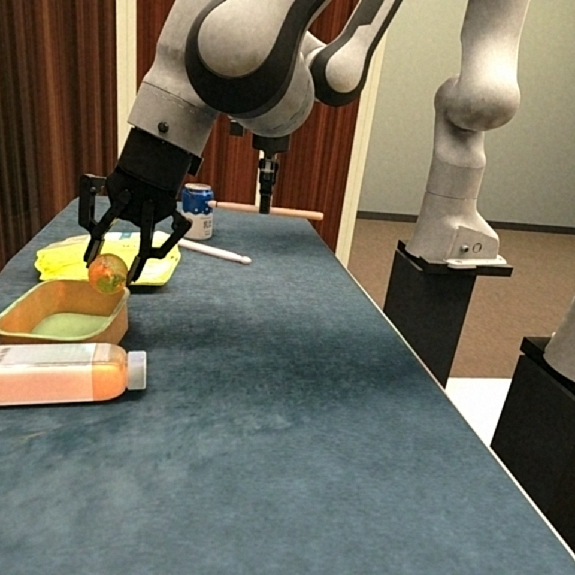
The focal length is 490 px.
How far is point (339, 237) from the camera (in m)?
2.261
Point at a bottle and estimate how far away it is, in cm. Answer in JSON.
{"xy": [39, 381], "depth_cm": 48.3}
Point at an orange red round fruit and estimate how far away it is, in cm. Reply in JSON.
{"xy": [107, 274], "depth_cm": 56.1}
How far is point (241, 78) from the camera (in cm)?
40.7
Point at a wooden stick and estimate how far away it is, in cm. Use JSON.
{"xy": [188, 243], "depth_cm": 101.0}
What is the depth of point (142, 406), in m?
0.514
